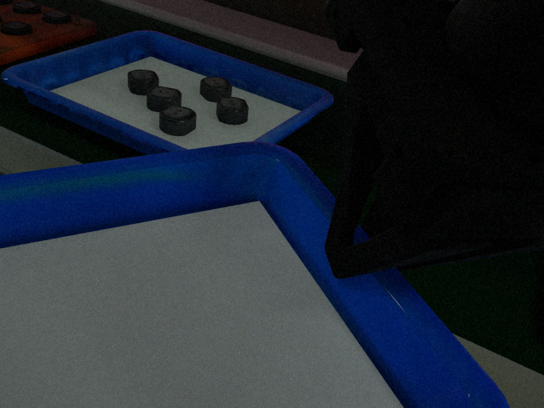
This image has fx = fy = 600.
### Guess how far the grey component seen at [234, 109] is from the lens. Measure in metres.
0.484

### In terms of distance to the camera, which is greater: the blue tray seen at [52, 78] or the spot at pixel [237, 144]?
blue tray seen at [52, 78]

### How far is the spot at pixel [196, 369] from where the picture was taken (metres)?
0.195

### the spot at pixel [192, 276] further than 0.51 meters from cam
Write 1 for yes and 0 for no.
0

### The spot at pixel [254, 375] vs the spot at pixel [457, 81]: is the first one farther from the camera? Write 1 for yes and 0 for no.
1

